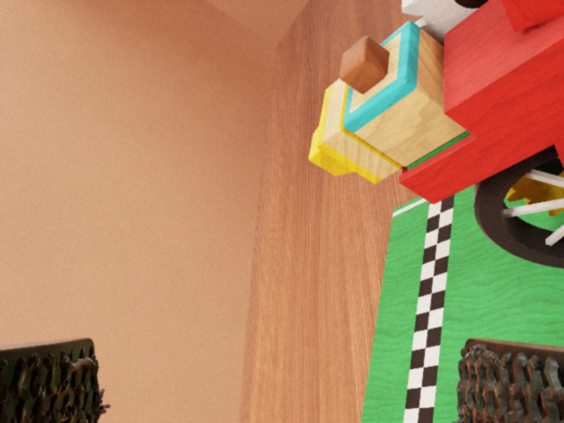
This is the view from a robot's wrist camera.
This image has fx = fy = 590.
In terms of distance to the camera, which is greater: the wooden block at x=460, y=137 or the point at x=24, y=216?
Answer: the point at x=24, y=216
In terms of distance to the camera, which is greater: the cube at x=418, y=124 or the point at x=374, y=272?
Answer: the point at x=374, y=272
In terms of distance to the camera, which is greater: the point at x=452, y=222 or the point at x=88, y=63?
Answer: the point at x=88, y=63
In terms of distance to the camera, which is greater: the point at x=185, y=43 or the point at x=226, y=413?
Answer: the point at x=185, y=43
I need the actual distance from the point at x=88, y=63 to the cube at x=418, y=124, not the on-screen one.
Answer: approximately 24.5 inches
what depth is the point at x=128, y=322 at
Answer: approximately 21.5 inches
